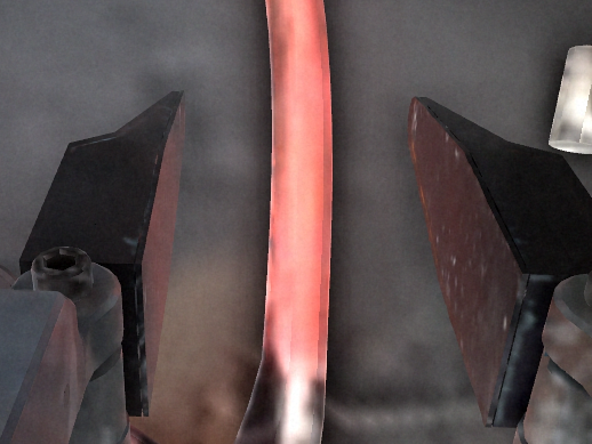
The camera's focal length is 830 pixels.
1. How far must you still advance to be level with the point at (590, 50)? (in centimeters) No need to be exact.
2 centimeters
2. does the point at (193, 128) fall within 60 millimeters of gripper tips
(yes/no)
yes
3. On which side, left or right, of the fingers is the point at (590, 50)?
right
